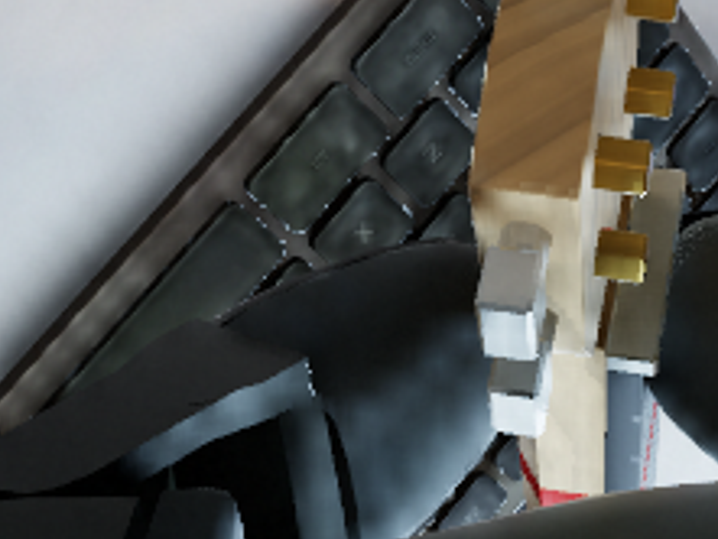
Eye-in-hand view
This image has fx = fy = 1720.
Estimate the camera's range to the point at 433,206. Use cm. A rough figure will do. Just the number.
32
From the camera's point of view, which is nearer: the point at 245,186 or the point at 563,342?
point at 563,342
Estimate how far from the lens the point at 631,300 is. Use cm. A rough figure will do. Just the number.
15
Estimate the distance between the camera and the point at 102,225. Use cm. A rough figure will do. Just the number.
30
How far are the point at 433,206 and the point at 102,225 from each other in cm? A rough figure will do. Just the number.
6
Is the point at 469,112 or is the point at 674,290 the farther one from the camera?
point at 469,112
